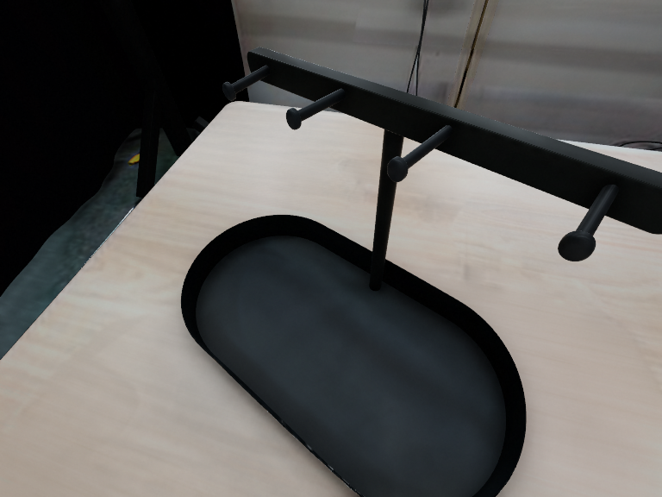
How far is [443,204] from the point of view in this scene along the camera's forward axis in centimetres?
38.1

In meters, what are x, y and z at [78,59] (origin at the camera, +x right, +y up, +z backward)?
(-0.996, 0.741, -1.250)

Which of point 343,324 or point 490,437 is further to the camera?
point 343,324

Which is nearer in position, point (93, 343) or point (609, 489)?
point (609, 489)

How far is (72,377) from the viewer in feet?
0.890

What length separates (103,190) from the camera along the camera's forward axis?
1.366m

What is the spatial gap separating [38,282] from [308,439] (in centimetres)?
130.4

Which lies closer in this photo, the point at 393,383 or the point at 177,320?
the point at 393,383

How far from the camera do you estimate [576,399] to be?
249 millimetres

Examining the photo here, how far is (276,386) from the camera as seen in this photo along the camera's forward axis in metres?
0.259

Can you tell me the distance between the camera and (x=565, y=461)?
8.87 inches

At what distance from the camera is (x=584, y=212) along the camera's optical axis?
1.199ft

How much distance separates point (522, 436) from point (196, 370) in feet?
0.818

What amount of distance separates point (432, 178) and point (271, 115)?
279 mm

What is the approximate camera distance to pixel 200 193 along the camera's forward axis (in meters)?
0.405

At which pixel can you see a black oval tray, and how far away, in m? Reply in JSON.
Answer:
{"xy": [247, 301], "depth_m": 0.307}

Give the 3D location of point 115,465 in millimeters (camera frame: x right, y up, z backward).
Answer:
(-157, -158, -232)

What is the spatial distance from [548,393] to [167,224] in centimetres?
41.1
